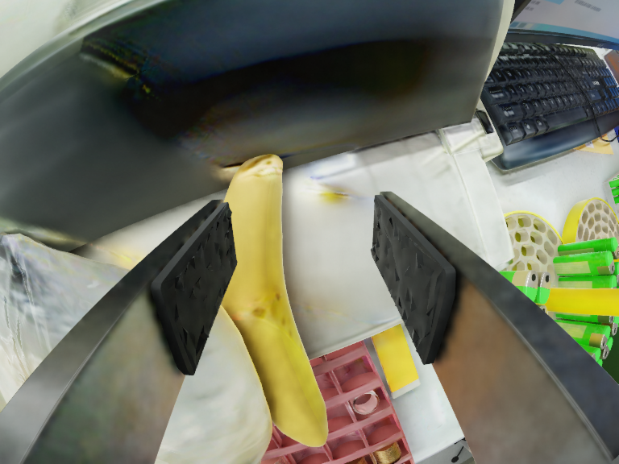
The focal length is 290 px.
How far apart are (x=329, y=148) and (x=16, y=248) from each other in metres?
0.18

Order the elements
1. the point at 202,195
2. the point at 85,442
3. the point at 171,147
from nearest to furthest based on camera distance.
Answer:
the point at 85,442 → the point at 171,147 → the point at 202,195

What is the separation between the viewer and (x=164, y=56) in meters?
0.08

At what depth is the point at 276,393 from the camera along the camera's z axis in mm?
117

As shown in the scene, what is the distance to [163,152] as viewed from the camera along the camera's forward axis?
0.12m

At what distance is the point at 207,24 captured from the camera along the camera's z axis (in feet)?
0.26

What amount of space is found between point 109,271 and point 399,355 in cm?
20.2

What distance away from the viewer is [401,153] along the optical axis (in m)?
0.17

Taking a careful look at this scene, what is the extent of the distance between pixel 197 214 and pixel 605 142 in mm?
550

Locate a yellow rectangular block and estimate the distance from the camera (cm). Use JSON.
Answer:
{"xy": [400, 375], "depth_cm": 20.4}

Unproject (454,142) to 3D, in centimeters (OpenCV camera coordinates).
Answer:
(9.5, -5.9, 16.9)

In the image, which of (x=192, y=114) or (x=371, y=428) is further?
(x=371, y=428)

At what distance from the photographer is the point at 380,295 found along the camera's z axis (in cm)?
15.8

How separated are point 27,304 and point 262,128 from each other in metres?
0.15

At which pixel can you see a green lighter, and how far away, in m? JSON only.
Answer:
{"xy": [601, 264], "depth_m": 0.155}

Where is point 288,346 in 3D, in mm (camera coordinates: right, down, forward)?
(-9, 51, 123)

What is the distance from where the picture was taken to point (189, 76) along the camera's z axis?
0.09 meters

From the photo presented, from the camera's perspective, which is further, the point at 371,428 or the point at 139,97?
the point at 371,428

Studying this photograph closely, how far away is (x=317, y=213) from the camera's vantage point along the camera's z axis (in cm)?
16.0
